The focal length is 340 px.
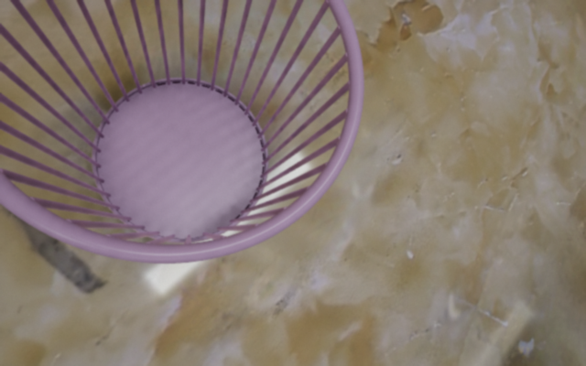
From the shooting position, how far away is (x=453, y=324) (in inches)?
7.46

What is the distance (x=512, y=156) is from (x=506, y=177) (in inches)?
0.57

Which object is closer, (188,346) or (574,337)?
(188,346)

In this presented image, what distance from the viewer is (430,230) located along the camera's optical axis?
0.193 meters

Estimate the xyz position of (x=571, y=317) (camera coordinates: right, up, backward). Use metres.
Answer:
(0.174, -0.084, -0.214)

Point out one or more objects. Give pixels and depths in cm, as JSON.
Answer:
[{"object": "pink ribbed holder", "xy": [206, 182], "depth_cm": 15.9}]

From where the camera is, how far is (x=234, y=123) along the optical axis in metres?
0.167

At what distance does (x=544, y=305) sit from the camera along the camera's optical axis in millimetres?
209

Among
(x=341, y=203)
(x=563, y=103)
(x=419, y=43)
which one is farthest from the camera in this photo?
(x=563, y=103)

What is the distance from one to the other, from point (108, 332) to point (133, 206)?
2.08 inches

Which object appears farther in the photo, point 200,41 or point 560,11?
point 560,11

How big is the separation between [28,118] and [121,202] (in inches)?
2.75

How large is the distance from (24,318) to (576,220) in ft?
1.010

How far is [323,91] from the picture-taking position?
18.6 cm

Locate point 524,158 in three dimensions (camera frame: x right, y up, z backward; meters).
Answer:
(0.149, 0.016, -0.221)

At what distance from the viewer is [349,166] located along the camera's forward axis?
0.605 feet

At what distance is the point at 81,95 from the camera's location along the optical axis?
0.152m

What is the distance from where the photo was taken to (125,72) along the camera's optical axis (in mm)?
158
